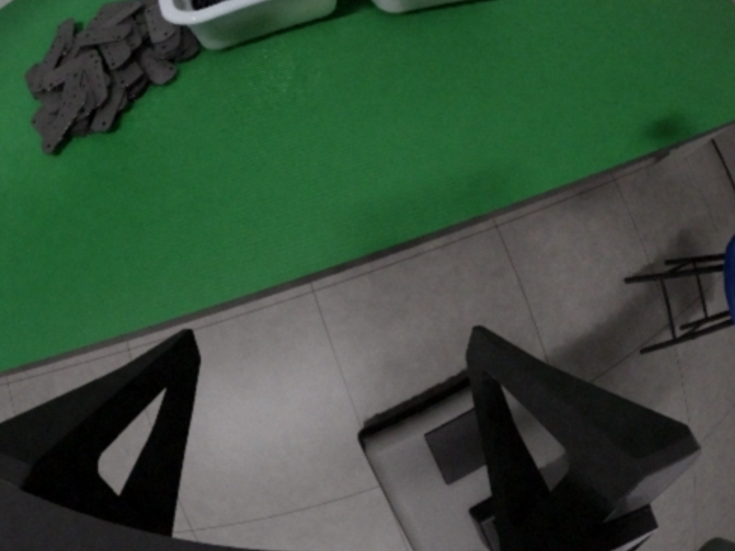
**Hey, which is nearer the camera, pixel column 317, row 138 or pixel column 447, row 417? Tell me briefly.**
Pixel column 317, row 138, it seems.

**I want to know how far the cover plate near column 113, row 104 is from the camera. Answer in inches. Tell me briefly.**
12.3 in or so.

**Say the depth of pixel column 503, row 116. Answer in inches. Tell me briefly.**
That's 14.2 in.

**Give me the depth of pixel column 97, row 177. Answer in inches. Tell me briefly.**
I'd say 12.2 in.

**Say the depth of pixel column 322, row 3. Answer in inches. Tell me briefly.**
Depth: 13.1 in.

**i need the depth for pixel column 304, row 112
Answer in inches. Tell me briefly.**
Somewhere near 13.4 in.

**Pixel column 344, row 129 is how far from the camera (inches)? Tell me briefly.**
Pixel column 344, row 129 sits about 13.4 in away.

